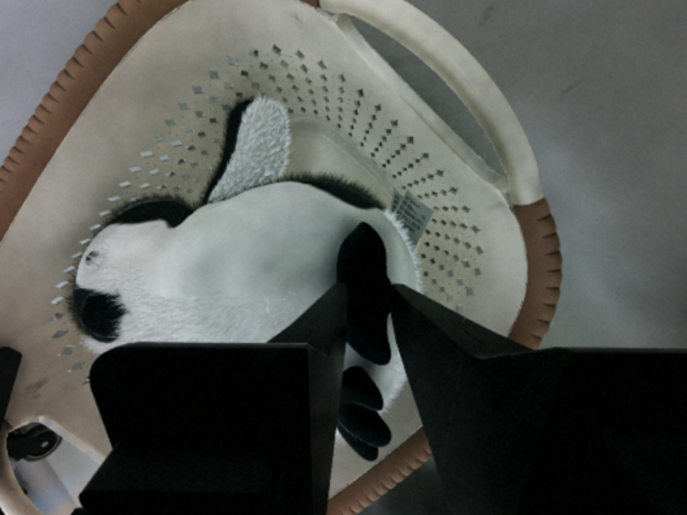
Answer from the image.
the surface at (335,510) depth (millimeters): 156
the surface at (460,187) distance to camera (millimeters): 160
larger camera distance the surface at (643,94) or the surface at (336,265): surface at (643,94)
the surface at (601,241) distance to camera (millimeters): 227
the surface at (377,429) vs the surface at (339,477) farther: surface at (339,477)
